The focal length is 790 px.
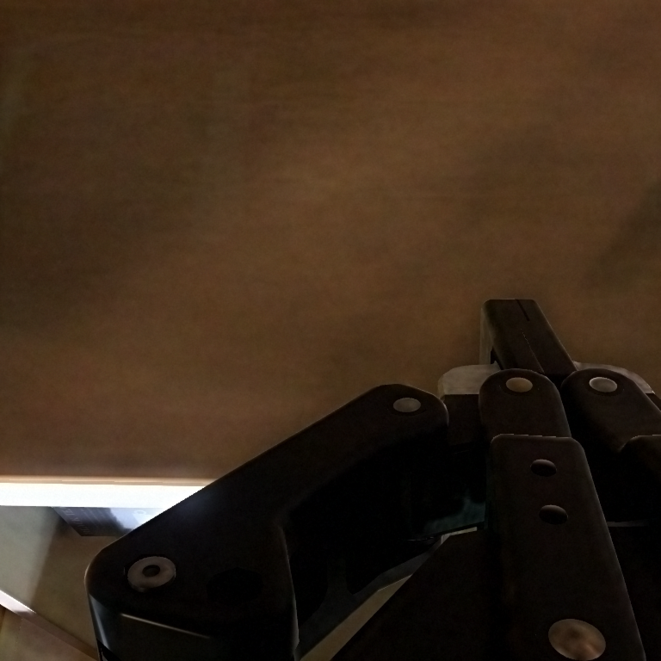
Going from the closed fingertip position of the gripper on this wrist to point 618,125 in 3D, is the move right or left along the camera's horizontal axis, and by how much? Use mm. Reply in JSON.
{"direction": "right", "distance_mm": 42}

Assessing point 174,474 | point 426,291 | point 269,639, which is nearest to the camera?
point 269,639

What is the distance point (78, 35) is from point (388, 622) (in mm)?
220

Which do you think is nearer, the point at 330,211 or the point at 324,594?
the point at 324,594

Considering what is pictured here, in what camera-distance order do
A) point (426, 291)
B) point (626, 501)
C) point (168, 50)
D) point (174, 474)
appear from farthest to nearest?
point (168, 50), point (426, 291), point (174, 474), point (626, 501)

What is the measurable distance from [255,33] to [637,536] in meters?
0.20

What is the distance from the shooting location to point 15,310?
192 mm

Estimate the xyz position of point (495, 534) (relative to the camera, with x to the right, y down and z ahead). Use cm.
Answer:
(1.8, 2.3, 8.8)

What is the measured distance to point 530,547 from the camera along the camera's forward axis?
8.1 cm

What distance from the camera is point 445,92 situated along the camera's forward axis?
0.23 meters

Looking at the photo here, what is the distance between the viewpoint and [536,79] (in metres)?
0.23

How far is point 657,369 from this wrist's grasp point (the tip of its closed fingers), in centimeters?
3.9

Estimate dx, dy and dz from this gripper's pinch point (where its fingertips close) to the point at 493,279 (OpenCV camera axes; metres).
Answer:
(0.003, -0.015, 0.024)

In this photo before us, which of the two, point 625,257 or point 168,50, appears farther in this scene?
point 168,50

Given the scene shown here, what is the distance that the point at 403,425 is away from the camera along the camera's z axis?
0.370 ft

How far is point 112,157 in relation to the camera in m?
0.22

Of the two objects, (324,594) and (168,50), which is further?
(168,50)

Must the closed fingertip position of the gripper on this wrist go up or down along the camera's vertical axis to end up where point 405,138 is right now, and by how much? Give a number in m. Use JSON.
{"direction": "up", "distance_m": 0.055}

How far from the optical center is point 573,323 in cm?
18.5

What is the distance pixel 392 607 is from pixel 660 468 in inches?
1.42

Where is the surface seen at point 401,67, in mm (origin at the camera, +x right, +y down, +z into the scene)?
(21, -78, 233)

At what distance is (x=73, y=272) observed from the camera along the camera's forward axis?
19.7 centimetres

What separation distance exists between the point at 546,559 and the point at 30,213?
6.77 inches

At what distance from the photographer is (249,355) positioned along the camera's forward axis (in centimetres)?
18.3

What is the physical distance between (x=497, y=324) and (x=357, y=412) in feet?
0.15

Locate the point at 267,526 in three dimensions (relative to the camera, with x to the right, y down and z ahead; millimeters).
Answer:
(-7, 23, 92)

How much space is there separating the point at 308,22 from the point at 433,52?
1.59 inches
